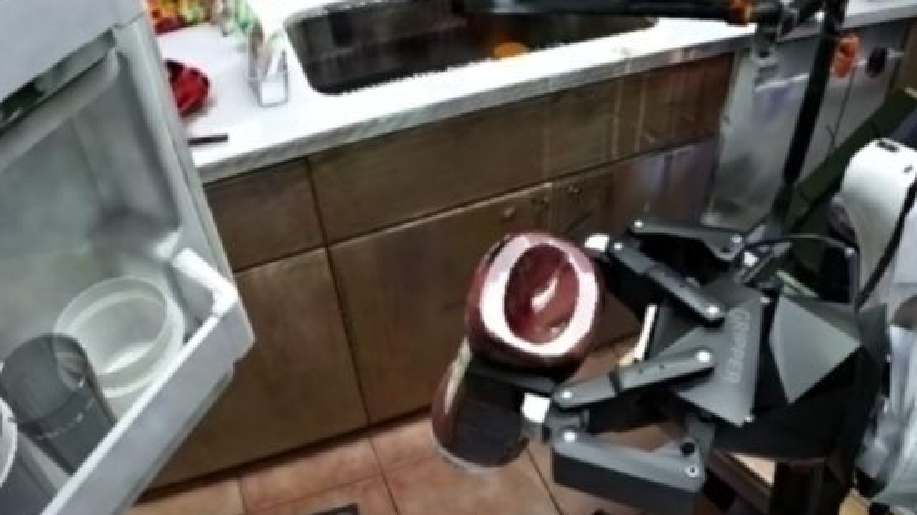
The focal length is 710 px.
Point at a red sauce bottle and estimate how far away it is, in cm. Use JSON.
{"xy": [546, 285], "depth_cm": 30.8}
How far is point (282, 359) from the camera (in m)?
1.434
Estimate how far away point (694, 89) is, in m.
1.376
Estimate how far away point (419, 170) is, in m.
1.263
